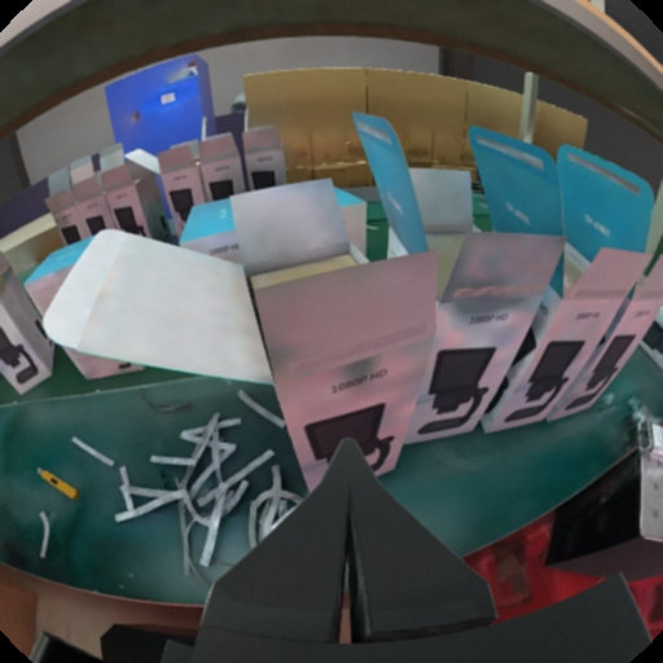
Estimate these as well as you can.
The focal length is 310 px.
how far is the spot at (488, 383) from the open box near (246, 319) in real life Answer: About 26.2 centimeters.
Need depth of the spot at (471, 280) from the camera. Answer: Around 20.2 centimeters.
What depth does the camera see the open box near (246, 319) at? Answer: Approximately 20.8 centimeters.
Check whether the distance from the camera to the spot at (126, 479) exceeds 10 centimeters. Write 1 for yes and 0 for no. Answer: 1
